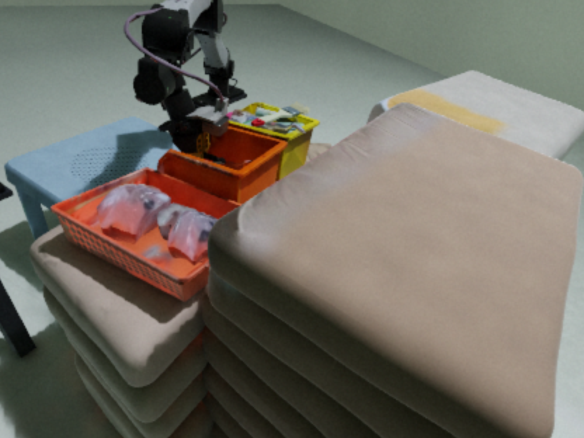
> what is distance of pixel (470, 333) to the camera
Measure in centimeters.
34.9
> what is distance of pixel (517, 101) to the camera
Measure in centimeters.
108.6
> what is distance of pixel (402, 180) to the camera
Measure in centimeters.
54.8
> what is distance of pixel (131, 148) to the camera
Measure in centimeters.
117.1
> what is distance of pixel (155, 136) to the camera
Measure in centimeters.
124.6
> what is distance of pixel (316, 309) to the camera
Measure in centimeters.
36.5
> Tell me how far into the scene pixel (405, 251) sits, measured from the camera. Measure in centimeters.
42.4
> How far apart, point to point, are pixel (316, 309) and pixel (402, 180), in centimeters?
26.8
